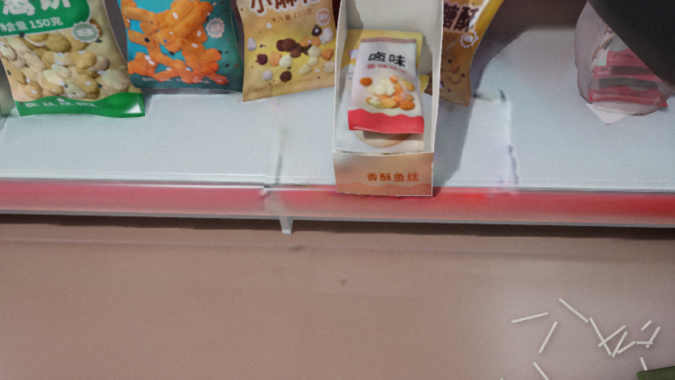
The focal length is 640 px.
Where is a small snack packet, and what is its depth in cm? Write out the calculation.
Location: (393, 81)
Opposite edges: (352, 85), (418, 85)
Apparent size = 418 - 352 = 66 px
True size ≈ 7.0 cm
Distance from the camera = focal length × true size / apparent size = 640 × 7.0 / 66 = 67.9 cm
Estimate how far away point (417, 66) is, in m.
0.716
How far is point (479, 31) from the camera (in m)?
0.768
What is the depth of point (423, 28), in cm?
74.0
